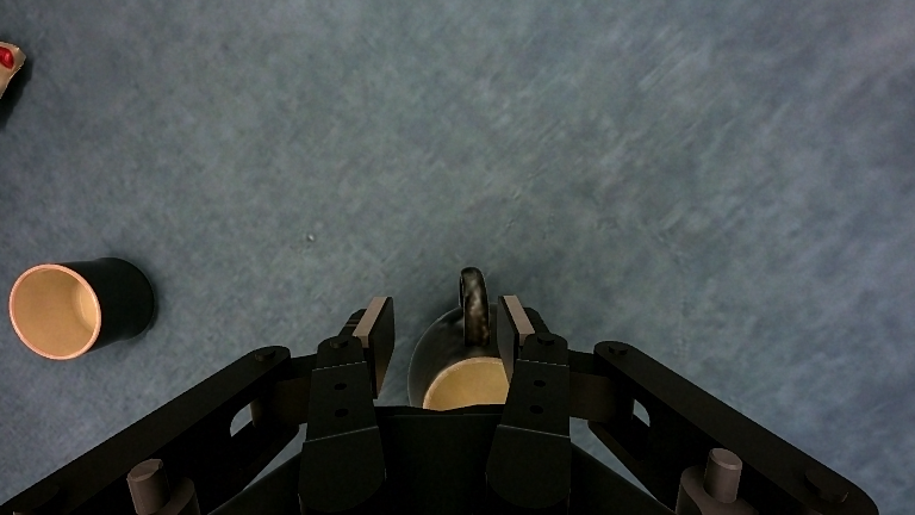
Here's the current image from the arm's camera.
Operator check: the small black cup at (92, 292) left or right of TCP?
left
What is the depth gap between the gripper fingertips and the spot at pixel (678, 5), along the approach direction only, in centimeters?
10.8 cm
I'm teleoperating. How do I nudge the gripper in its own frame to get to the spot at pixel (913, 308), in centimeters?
27.7 cm to the right, 2.4 cm down, 7.0 cm forward
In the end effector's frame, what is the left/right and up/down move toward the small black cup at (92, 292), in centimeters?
20.3 cm to the left, 1.2 cm down
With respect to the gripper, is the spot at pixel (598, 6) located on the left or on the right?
right
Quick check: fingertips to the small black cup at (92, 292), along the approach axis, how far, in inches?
2.9 in
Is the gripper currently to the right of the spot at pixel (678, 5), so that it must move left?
no
